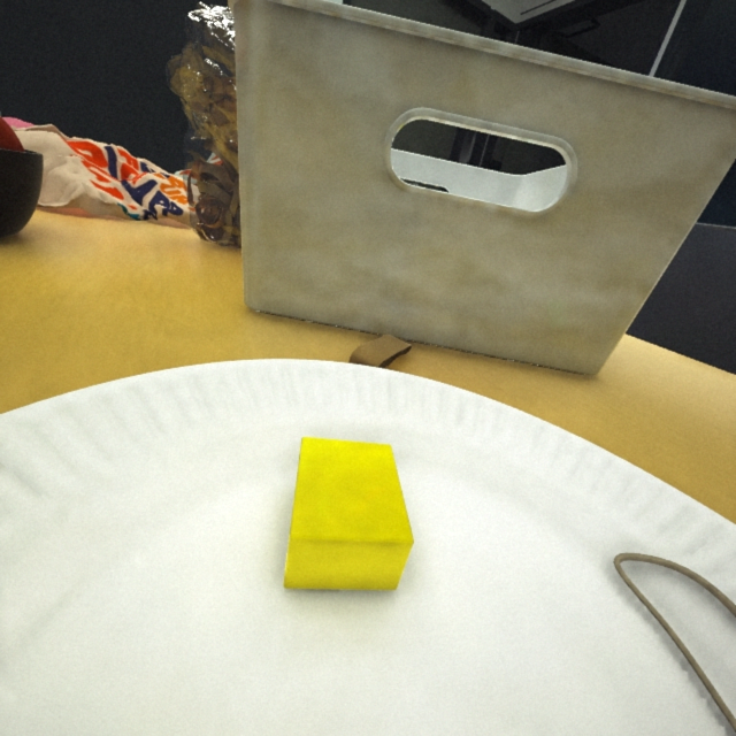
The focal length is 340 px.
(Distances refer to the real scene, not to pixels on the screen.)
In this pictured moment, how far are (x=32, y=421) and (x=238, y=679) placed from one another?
0.247ft

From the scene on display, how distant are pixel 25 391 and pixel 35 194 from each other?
276mm

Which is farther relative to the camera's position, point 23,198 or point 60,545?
point 23,198

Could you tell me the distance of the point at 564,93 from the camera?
0.555 ft

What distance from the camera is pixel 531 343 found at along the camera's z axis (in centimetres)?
23.2

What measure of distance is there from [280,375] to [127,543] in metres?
0.067

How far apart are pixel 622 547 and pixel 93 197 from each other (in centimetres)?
61.2

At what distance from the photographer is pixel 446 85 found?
17.0cm

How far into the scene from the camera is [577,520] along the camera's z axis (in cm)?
10.6

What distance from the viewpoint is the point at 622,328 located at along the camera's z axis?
0.226m

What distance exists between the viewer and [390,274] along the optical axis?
0.215m

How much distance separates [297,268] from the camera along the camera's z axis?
0.711ft

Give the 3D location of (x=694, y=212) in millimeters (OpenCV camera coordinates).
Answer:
(184, -88, 192)

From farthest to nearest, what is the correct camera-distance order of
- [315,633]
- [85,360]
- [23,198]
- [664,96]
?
[23,198], [664,96], [85,360], [315,633]

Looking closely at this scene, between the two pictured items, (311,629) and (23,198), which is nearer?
(311,629)

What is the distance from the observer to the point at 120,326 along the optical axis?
0.590ft

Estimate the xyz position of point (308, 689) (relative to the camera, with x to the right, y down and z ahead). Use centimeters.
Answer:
(-1.1, 5.8, 6.1)

